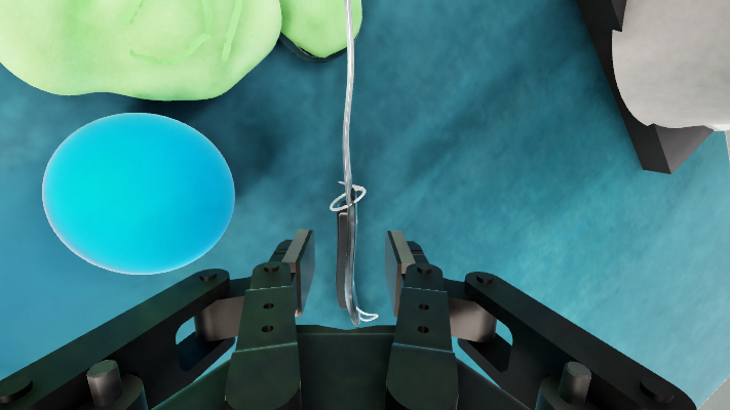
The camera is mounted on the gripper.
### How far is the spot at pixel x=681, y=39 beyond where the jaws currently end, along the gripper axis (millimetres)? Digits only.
55

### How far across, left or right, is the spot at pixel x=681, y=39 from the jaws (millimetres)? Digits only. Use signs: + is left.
-176

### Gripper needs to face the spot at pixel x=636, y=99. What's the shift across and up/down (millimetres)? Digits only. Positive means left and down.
-182, -68

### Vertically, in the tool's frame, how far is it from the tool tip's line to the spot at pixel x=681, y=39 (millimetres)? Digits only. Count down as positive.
-98

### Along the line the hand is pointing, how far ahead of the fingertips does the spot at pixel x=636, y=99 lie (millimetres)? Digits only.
83

